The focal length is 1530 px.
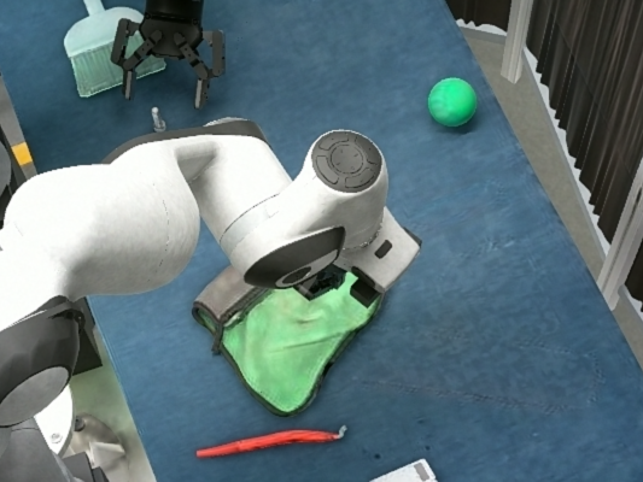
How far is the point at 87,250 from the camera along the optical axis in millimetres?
1196

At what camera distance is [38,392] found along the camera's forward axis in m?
1.161

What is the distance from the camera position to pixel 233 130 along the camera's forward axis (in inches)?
59.44

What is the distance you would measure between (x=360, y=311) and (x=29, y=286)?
2.530 feet

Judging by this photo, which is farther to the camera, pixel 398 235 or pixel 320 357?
pixel 320 357

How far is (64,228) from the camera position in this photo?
1.189 m

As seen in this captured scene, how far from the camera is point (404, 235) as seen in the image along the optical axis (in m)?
1.601

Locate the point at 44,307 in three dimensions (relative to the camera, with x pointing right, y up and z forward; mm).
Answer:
(-212, -51, 1171)

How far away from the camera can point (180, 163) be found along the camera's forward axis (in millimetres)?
1426

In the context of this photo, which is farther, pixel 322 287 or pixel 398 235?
pixel 322 287

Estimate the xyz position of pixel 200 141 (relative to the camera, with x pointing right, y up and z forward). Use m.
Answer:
(-0.115, 0.095, 1.462)

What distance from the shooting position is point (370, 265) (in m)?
1.586

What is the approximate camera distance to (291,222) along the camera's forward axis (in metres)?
1.470

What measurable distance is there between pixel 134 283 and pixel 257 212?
9.49 inches

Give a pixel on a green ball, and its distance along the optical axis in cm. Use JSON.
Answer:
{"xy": [446, 104], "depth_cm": 196.8}

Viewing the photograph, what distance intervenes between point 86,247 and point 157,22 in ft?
2.720

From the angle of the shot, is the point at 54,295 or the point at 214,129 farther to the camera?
the point at 214,129

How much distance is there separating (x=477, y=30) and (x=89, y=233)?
1.676m
